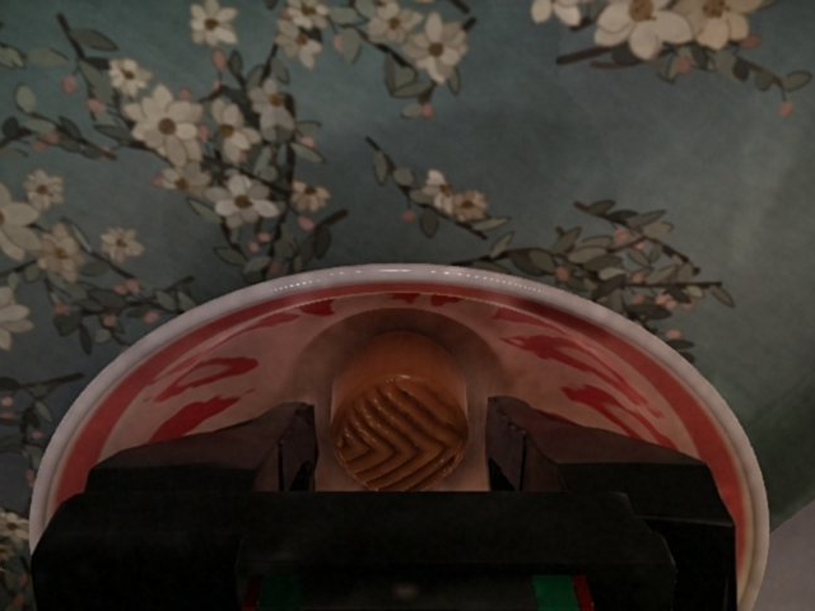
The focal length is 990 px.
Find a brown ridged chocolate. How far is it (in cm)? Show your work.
Pixel: (420, 391)
Opposite edges: (331, 411), (467, 411)
Apparent span = 467 − 331 = 136 px
Physical span ≈ 2.7 cm
Depth = focal length × physical span / apparent span = 990 × 2.7 / 136 = 19.7 cm
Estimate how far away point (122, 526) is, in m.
0.111
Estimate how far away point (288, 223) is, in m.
0.196
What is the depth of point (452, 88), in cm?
18.2
